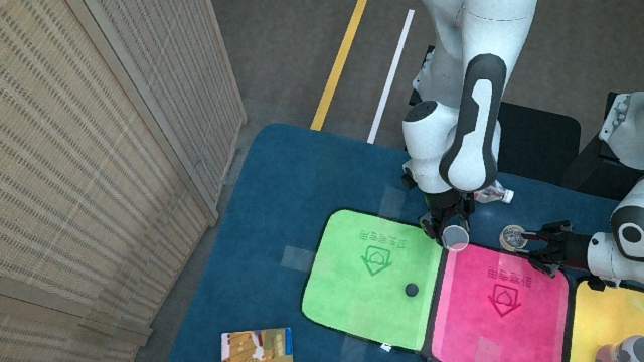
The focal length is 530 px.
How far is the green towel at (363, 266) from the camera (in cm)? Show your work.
Actual span ≈ 37.0 cm
Endpoints: (336, 209), (404, 352)
Span in the image = √((404 - 336)² + (352 - 209)²) = 158 px
Distance = focal length · actual span / span in the image = 530 · 37.0 / 158 = 124.1 cm
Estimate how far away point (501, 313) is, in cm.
118.4
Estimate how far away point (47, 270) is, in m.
1.187
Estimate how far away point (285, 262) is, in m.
1.256
